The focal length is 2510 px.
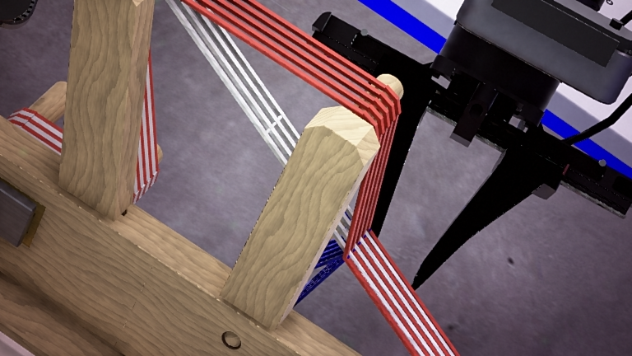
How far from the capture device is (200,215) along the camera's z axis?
128.4cm

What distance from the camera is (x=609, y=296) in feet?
4.450

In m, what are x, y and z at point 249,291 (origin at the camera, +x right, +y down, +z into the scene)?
(-0.030, 0.051, 1.123)

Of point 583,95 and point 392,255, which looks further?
point 583,95

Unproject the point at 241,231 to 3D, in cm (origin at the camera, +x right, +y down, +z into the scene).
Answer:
(-3.8, 2.8, 128.7)

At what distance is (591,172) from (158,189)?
0.234 m

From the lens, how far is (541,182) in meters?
1.155

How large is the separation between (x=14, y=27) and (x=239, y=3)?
14.3 centimetres

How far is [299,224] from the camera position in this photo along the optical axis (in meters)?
1.091

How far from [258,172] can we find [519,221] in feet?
0.500

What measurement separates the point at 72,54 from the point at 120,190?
0.071 metres

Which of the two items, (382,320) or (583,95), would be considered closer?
(382,320)

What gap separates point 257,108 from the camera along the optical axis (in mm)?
1117

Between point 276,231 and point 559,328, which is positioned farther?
point 559,328

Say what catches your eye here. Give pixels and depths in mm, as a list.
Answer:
- warp (378, 271): 1138 mm

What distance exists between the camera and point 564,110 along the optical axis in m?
1.472

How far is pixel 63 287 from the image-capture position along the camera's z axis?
1171mm

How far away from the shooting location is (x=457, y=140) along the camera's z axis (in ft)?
3.915
